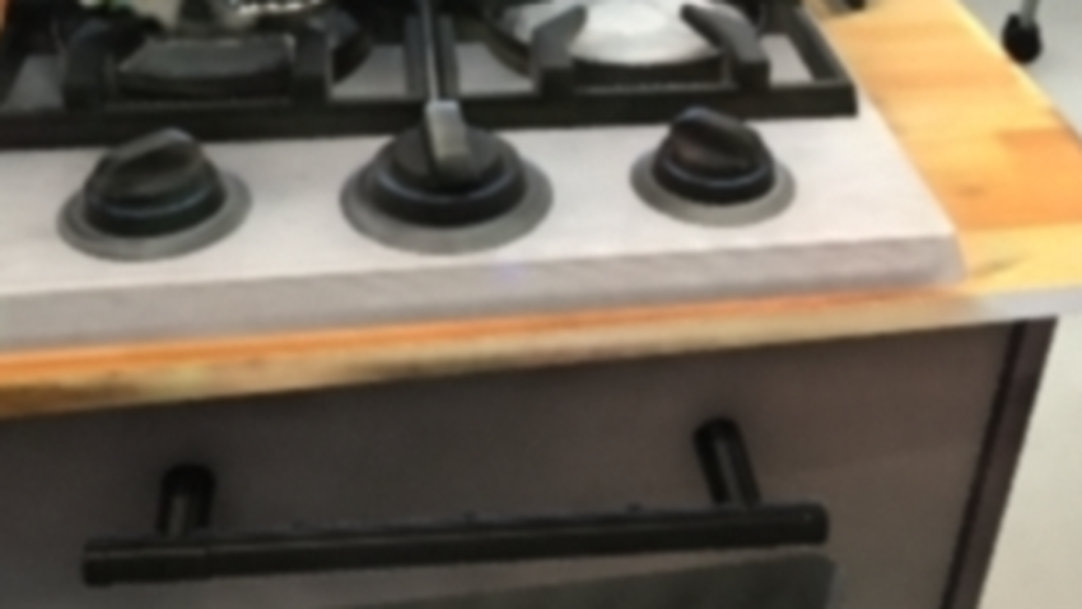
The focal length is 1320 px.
1. the stove knob located at (159, 169) how wide
Round it.
Around 4 cm
